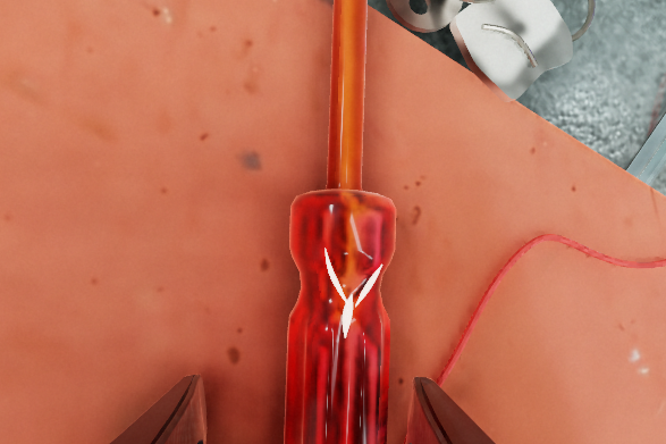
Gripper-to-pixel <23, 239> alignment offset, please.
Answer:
Left 2.2 inches, up 1.2 inches
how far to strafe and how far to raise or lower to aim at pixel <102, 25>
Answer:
Left 1.6 inches, up 2.7 inches
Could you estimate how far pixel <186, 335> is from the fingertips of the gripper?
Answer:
1.1 inches
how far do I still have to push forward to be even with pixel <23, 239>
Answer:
0.6 inches
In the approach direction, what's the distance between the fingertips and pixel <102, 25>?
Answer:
1.4 inches
